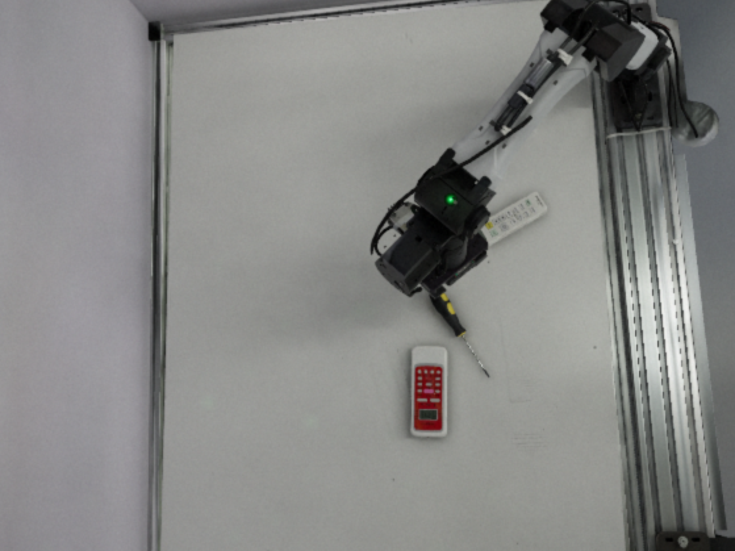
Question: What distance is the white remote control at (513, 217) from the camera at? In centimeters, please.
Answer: 129 cm

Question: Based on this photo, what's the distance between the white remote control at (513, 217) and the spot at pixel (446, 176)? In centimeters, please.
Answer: 38 cm

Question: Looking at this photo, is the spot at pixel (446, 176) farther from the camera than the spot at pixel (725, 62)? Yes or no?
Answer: no

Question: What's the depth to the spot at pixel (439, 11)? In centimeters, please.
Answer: 139 cm

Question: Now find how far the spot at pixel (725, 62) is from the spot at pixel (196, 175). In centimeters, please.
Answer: 86 cm

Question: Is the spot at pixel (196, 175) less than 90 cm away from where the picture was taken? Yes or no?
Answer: no

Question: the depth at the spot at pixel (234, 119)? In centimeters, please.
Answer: 141 cm

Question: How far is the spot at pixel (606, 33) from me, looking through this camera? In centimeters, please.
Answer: 89 cm

